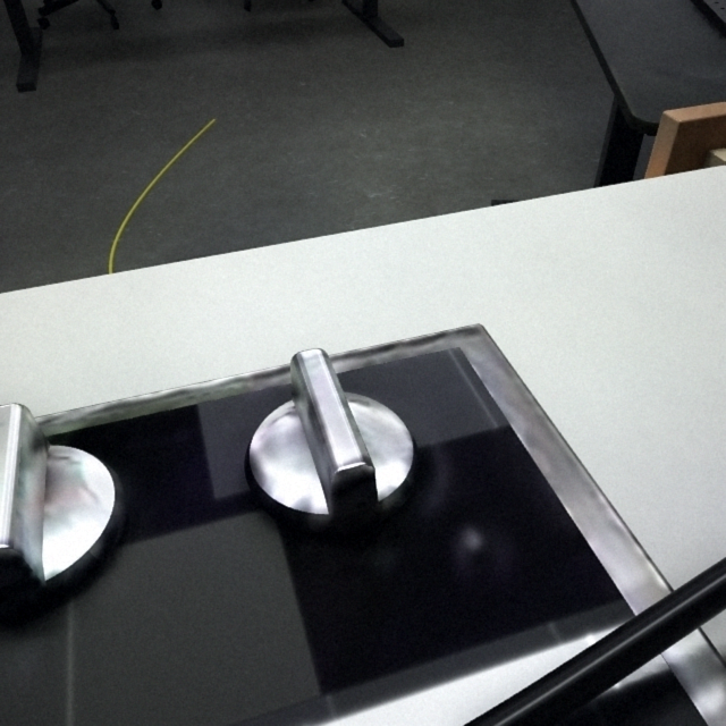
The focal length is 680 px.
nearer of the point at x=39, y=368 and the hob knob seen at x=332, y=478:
The hob knob seen at x=332, y=478.
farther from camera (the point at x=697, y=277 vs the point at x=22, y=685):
The point at x=697, y=277.
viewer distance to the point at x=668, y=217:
10.7 inches.
